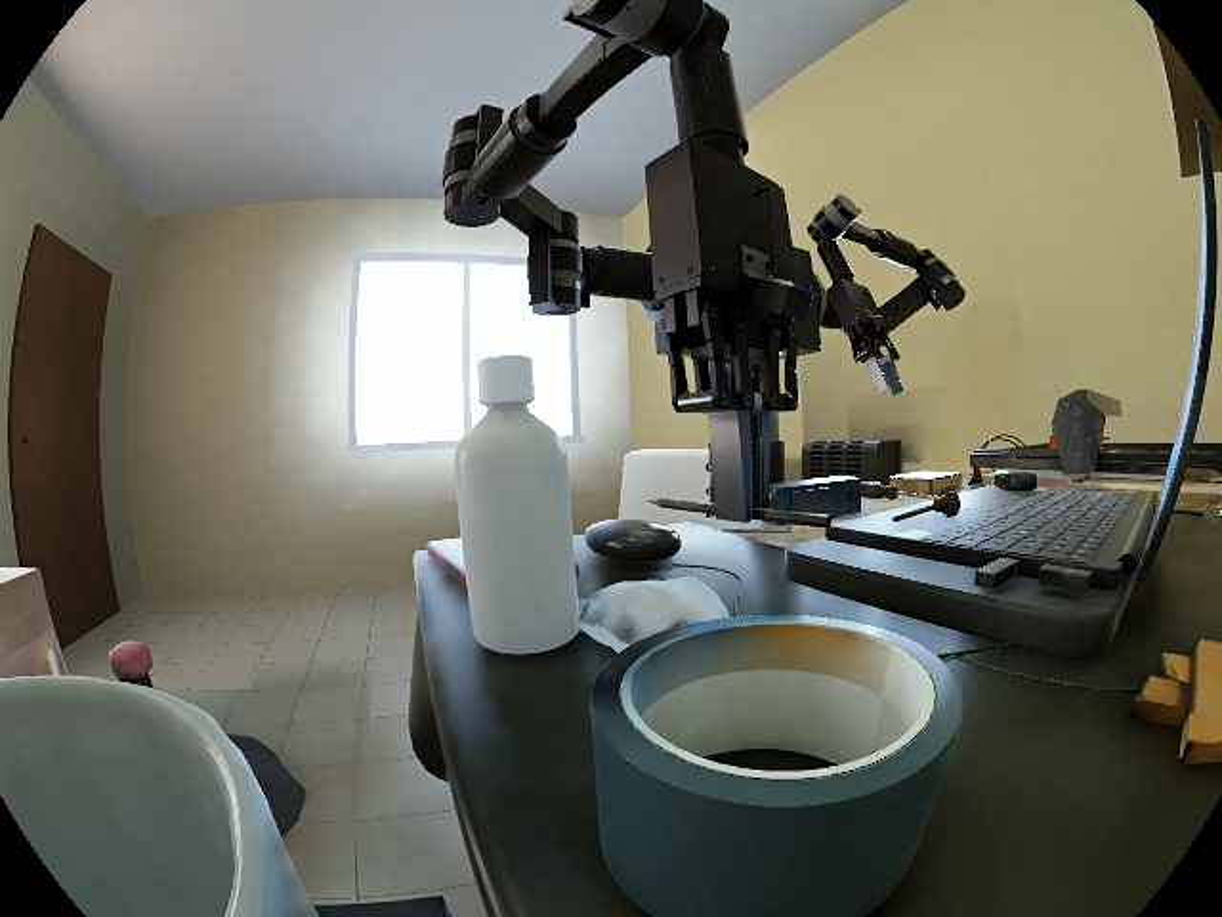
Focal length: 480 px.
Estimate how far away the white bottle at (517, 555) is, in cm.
23.5
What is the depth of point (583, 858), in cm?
9.2
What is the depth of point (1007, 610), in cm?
16.6
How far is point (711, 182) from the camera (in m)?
0.237
